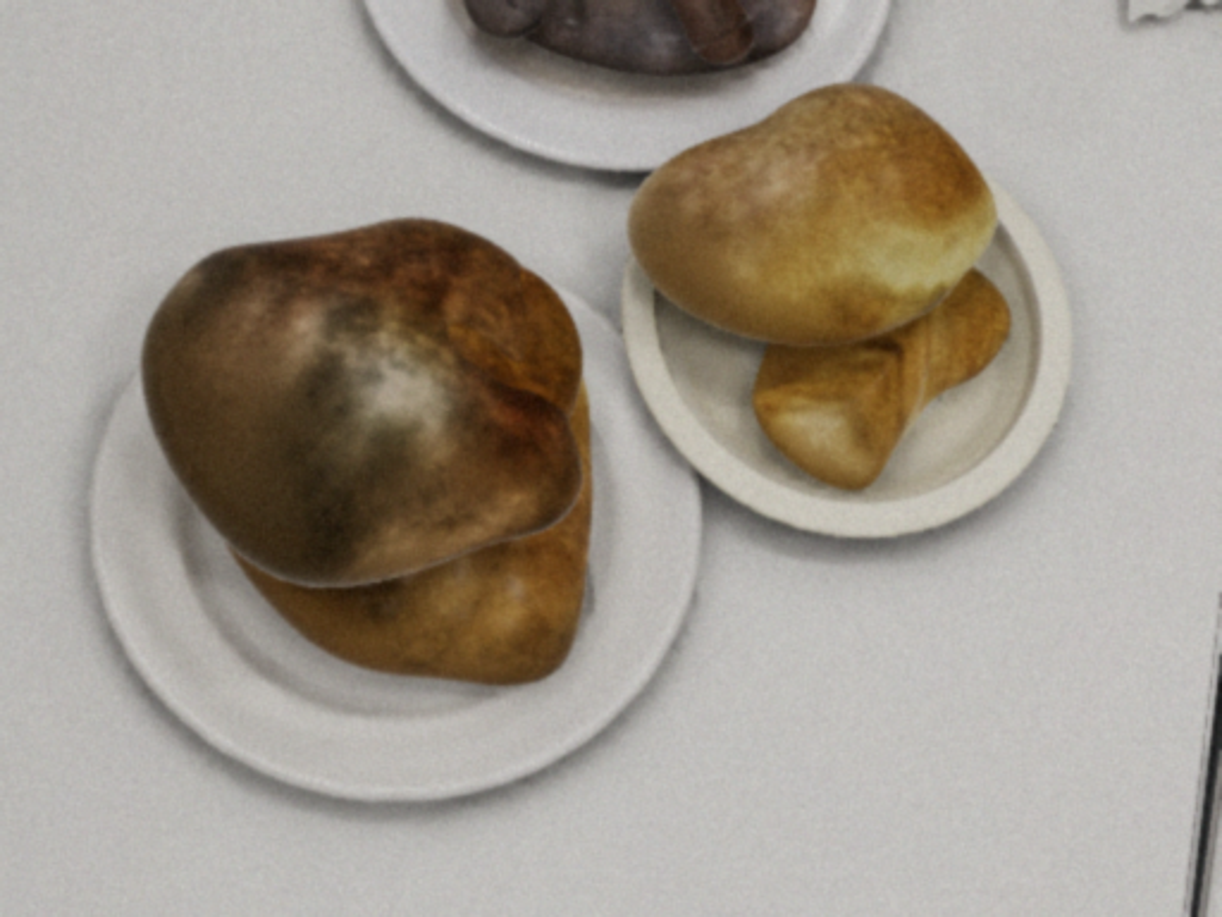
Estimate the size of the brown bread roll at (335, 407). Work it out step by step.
True span: about 12.6 cm
Endpoints: (155, 438), (582, 367)
Span in the image = sqrt((582 - 155)^2 + (438 - 367)^2) = 433 px
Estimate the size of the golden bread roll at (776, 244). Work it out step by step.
True span: about 10.3 cm
Endpoints: (666, 298), (966, 154)
Span in the image = sqrt((966 - 666)^2 + (298 - 154)^2) = 333 px
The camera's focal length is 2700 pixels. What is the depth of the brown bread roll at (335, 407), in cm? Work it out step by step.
Distance = focal length * true span / span in the image = 2700 * 12.6 / 433 = 78.6 cm
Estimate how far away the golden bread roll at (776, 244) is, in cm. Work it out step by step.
Distance = focal length * true span / span in the image = 2700 * 10.3 / 333 = 83.5 cm
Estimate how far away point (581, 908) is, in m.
0.800
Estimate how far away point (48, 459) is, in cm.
84.5
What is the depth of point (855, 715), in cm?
83.2
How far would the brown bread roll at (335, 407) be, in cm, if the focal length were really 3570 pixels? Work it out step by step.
Distance = focal length * true span / span in the image = 3570 * 12.6 / 433 = 103.9 cm
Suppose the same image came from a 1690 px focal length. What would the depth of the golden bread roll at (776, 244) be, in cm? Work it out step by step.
Distance = focal length * true span / span in the image = 1690 * 10.3 / 333 = 52.3 cm
